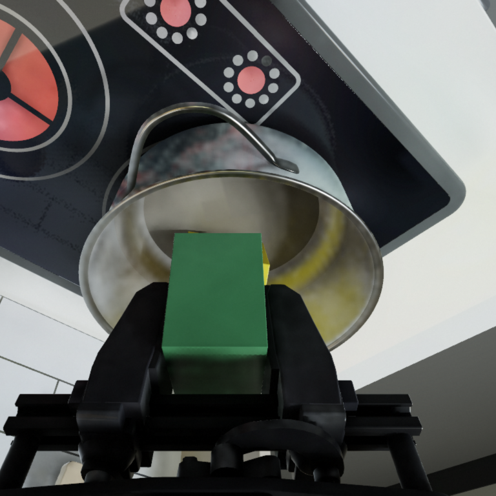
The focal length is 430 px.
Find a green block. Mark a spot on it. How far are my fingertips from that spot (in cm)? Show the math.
Where the fingertips would meet: pixel (218, 308), depth ≈ 14.2 cm
Green block: pixel (227, 310), depth ≈ 11.1 cm
Forward = object depth - fingertip depth = 11.1 - 14.2 = -3.1 cm
Right of the fingertips ≈ 0.3 cm
Down from the fingertips ≈ -0.4 cm
Straight-line distance = sqrt(forward^2 + right^2 + down^2) = sqrt((-3.1)^2 + 0.3^2 + (-0.4)^2) = 3.1 cm
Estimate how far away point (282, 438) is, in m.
0.089
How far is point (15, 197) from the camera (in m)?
0.205
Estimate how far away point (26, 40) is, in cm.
15.7
